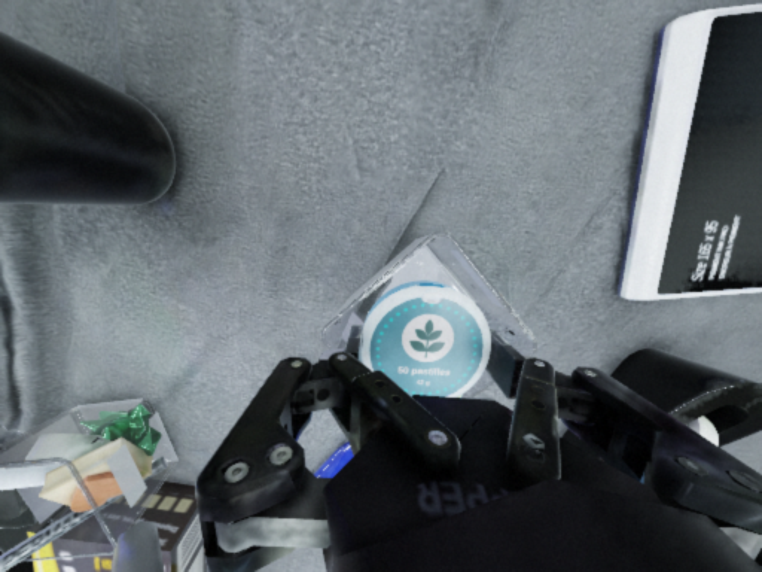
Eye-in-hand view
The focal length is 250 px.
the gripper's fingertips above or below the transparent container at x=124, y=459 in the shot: Above.
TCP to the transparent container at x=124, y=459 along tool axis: 2.4 cm.
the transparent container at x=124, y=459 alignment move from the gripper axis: Left by 24.9 cm, down by 12.6 cm.
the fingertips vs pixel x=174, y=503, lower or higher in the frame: Higher.
